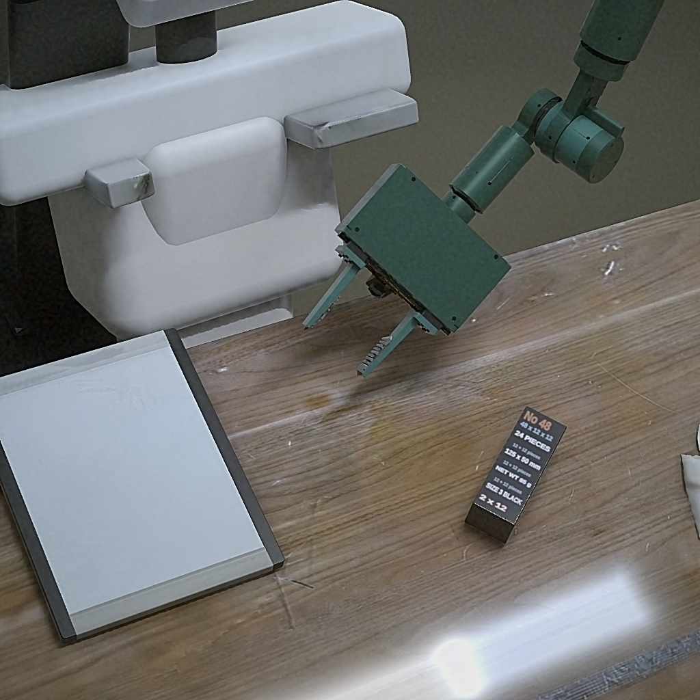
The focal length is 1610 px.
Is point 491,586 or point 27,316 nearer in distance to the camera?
point 491,586

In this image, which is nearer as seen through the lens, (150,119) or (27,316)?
(150,119)

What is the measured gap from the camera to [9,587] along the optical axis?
145.3 cm

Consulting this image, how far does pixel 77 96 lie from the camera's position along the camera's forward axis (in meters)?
1.75

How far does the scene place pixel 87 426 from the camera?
1.54 metres

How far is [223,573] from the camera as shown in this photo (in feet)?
4.85

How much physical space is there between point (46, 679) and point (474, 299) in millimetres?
539

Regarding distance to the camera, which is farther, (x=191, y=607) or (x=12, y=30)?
(x=12, y=30)

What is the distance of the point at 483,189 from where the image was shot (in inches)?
61.58

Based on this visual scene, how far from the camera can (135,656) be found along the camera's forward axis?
4.707 ft

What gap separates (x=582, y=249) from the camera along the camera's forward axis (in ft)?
5.82

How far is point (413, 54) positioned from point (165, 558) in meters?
1.83

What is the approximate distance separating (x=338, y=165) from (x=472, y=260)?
1.39 meters

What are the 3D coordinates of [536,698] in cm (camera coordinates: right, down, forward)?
(17.0, 31.8, 147.1)

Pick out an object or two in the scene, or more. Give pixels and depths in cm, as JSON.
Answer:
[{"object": "black box", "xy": [533, 429], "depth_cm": 158.5}, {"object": "rectangular panel", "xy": [74, 469], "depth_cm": 151.6}]

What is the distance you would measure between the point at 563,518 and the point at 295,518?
26.5 cm

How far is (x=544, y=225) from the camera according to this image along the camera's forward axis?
2925mm

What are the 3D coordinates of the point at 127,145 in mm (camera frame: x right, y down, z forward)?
(-246, -226, 1782)
